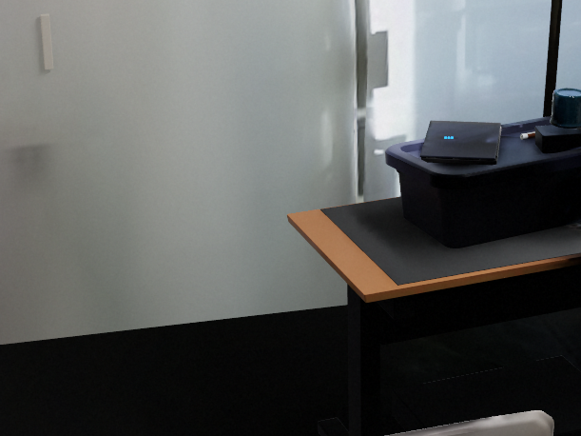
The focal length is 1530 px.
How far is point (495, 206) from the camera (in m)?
4.23
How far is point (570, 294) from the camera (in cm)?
452.4
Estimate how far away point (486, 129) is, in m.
4.47
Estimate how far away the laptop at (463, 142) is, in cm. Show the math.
Actual size ~ 21.4 cm
Endpoints: (424, 140), (499, 144)
Apparent size = sqrt((499 - 424)**2 + (144 - 140)**2) = 75 px
Distance from the camera = focal length * actual size / apparent size = 1530 * 21.4 / 75 = 436.6 cm
